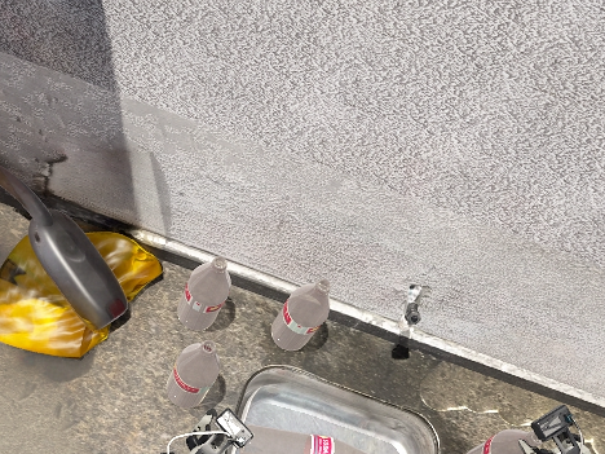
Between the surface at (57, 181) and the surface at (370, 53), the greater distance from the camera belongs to the surface at (57, 181).
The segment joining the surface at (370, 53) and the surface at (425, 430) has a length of 1.14 metres.
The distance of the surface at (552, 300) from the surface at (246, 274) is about 0.64 metres.
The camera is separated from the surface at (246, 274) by 2.69 metres.
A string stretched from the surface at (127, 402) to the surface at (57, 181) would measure 0.46 metres.
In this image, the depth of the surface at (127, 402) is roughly 2.61 metres.
